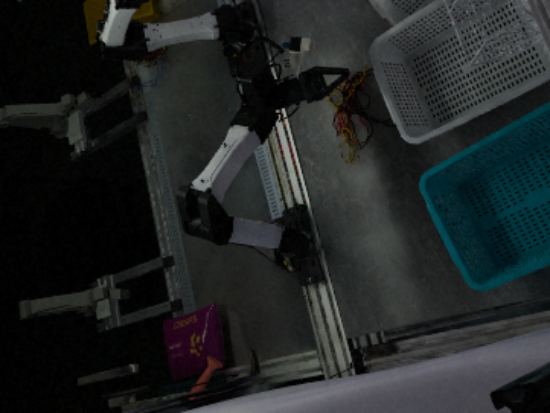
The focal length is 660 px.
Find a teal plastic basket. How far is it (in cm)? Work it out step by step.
Location: (509, 272)
Edge pixels: (490, 135), (546, 265)
Size in the image = √((546 − 490)² + (265 − 135)²) = 142 px
Actual size ≈ 26.2 cm
Distance = focal length × actual size ÷ size in the image = 660 × 26.2 ÷ 142 = 121.8 cm
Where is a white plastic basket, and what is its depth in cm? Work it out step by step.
Location: (421, 134)
Edge pixels: (429, 3), (484, 113)
Size in the image = √((484 − 429)² + (113 − 3)²) = 123 px
Actual size ≈ 26.7 cm
Distance = focal length × actual size ÷ size in the image = 660 × 26.7 ÷ 123 = 143.3 cm
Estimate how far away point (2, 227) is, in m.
2.81
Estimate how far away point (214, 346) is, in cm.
178.9
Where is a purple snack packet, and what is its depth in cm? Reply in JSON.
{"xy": [195, 342], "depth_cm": 180.5}
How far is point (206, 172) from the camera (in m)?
1.39
